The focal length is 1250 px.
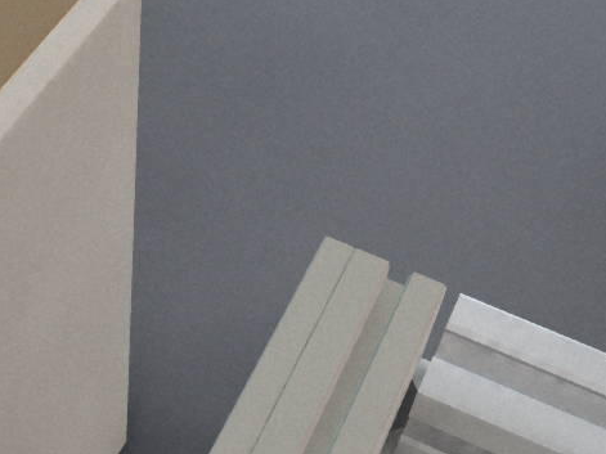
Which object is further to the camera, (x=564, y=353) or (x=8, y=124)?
(x=8, y=124)

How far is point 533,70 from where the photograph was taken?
1205 mm

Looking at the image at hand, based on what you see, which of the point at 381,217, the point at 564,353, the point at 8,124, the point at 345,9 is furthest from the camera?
the point at 345,9

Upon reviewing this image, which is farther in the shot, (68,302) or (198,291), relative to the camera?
(198,291)

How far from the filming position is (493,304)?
102.2cm

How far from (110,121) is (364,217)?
19.71 inches

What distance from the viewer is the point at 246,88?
1.142 m

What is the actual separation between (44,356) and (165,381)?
0.313m

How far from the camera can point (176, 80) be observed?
1137 millimetres

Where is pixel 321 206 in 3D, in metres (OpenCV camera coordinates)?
(0.015, -0.017, 1.064)

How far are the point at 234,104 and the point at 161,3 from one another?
148mm

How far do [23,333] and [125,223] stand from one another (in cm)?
10.3

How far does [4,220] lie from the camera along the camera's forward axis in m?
0.512

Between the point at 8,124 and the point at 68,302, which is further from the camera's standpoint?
the point at 68,302

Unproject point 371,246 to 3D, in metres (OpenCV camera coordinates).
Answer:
(0.056, 0.016, 1.044)

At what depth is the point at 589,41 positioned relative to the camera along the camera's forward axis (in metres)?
1.241

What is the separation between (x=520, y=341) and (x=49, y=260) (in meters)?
0.285

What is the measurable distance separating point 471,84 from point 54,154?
27.79 inches

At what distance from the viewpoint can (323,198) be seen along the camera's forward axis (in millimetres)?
1070

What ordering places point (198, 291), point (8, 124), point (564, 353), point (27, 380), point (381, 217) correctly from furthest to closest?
point (381, 217), point (198, 291), point (27, 380), point (8, 124), point (564, 353)

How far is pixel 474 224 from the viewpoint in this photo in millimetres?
1073

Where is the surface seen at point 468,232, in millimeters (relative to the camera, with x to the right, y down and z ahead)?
(140, 4, 1067)

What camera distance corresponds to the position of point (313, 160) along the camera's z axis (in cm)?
109.7
